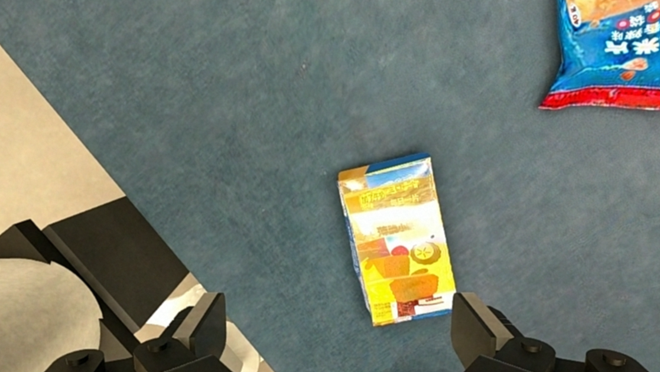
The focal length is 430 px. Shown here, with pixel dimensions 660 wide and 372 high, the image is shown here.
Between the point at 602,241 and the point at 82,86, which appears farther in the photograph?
the point at 602,241

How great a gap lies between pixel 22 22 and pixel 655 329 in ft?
2.300

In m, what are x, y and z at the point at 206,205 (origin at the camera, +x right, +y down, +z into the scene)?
(-0.122, 0.019, 0.422)

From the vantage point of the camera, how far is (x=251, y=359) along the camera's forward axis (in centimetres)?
83.1

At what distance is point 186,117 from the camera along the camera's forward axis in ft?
1.341

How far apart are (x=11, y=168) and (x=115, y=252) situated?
2.875 ft

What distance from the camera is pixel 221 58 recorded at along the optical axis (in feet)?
1.319

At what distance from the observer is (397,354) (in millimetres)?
450

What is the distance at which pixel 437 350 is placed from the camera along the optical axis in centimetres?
45.1

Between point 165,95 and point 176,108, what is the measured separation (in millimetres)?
15

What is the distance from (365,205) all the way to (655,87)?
29.3cm

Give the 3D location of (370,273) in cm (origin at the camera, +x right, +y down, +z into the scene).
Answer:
(3.9, 8.4, 40.7)

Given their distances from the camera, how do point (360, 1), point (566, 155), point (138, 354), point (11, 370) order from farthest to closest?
point (566, 155), point (360, 1), point (11, 370), point (138, 354)

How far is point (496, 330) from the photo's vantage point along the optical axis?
0.414ft

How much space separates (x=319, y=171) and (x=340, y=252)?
8.5cm

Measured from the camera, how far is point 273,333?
1.453ft

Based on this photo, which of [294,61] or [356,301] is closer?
[294,61]

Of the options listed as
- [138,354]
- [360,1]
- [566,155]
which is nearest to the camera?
[138,354]

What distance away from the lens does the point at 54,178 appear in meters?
1.127

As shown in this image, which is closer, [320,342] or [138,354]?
[138,354]

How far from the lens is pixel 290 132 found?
1.357 feet

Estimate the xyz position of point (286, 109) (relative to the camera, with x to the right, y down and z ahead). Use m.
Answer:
(-0.042, -0.074, 0.410)

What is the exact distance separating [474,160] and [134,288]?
0.393 metres
